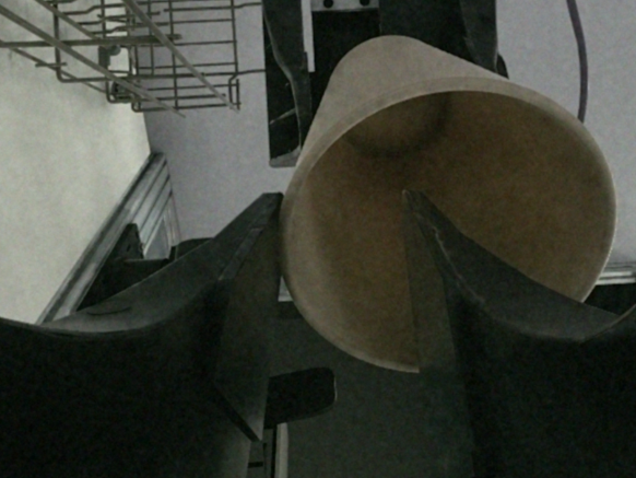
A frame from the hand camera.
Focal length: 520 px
Along the camera's viewing axis, the point at 263,292 is 12.1 centimetres out.
From where the picture was taken, the point at 419,200 is about 13.2 centimetres away.
The point at 219,177 lies at roughly 95.1 centimetres from the camera.
The distance from the camera to the point at 528,252 exceeds that to the point at 412,209 by 4.1 centimetres.
